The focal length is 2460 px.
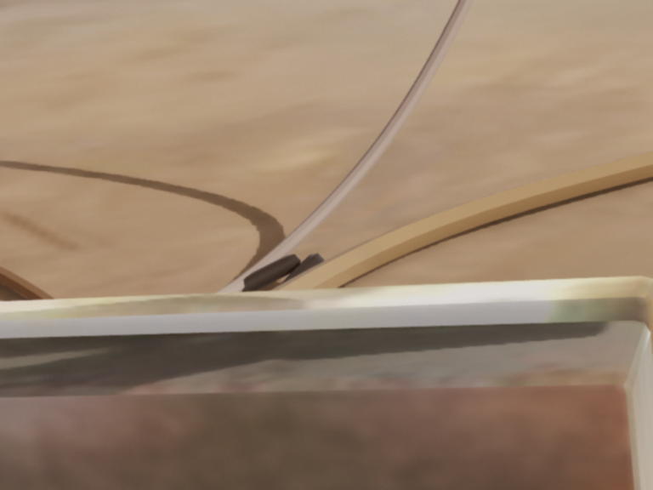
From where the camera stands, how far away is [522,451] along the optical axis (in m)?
0.510

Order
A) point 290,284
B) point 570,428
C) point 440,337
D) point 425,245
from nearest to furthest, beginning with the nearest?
1. point 570,428
2. point 440,337
3. point 290,284
4. point 425,245

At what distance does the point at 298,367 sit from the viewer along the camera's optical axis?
0.531m

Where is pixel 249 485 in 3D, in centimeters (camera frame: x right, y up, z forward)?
(-1.7, -5.2, 52.8)

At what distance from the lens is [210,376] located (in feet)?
1.745

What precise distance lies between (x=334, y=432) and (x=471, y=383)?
0.032 meters

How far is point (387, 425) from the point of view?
1.693 feet

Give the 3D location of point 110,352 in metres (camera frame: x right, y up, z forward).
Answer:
(-0.049, -0.024, 0.555)

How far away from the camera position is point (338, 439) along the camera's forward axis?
1.705 ft

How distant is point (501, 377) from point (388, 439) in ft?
0.091

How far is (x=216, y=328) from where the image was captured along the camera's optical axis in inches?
22.19

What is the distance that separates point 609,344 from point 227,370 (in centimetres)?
8.3

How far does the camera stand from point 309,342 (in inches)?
21.48

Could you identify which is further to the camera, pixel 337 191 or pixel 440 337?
pixel 337 191

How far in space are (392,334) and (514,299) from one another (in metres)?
0.028

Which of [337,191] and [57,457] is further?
[337,191]

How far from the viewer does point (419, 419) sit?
514 millimetres

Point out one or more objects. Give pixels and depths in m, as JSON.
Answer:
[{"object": "tan cord", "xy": [350, 270], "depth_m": 0.727}, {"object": "pale cable", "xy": [306, 225], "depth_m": 0.758}]
